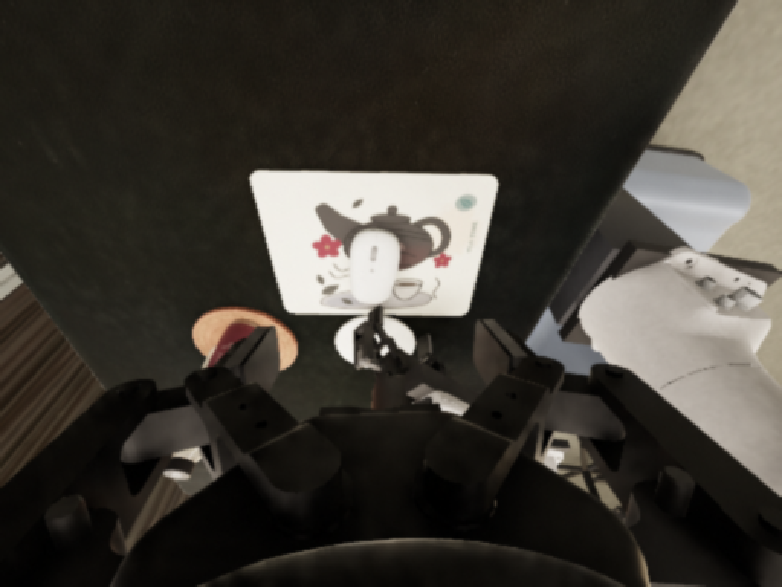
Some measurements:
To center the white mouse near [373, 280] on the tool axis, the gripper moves 0.1 inches to the left and 1.6 inches down.
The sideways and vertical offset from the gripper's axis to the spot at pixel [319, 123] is 2.0 inches to the left and 4.9 inches up.
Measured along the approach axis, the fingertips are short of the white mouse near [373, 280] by 10.0 inches.
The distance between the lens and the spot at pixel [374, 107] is 12.4 inches.
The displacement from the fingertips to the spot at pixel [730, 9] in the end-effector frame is 11.1 inches to the right, 7.9 inches up and 6.5 inches forward.
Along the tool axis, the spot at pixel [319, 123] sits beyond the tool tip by 8.6 inches.
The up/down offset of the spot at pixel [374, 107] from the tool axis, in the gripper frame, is 5.4 inches up.
